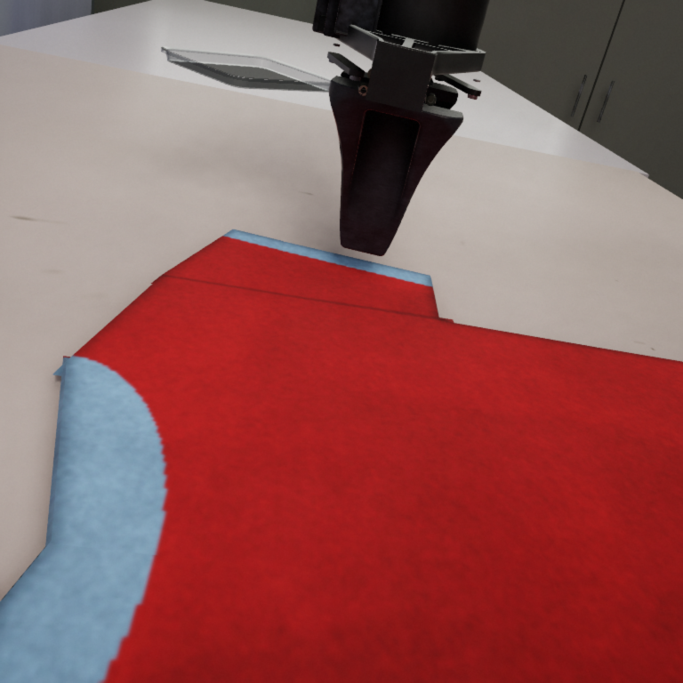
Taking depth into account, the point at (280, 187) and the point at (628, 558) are 331 mm apart.
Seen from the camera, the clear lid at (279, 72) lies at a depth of 911 mm.
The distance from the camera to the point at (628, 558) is 194 mm.
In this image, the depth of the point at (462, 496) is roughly 204 mm.
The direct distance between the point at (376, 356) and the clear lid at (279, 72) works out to 737 mm.
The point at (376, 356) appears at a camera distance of 269 mm.
